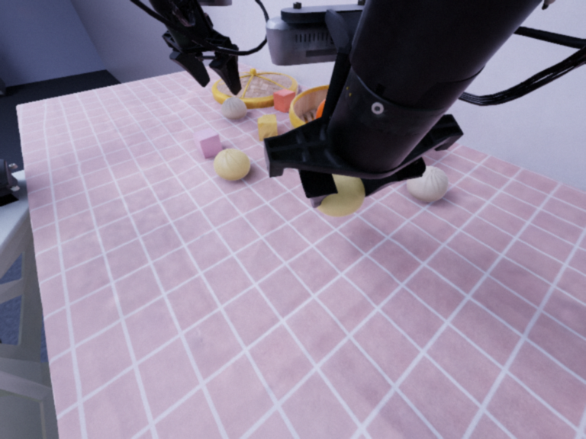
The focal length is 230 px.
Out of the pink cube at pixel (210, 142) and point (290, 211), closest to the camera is point (290, 211).
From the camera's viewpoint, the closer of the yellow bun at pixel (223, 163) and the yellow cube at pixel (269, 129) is the yellow bun.
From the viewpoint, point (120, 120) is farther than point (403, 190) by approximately 7 inches.
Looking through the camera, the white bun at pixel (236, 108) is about 19 inches away.
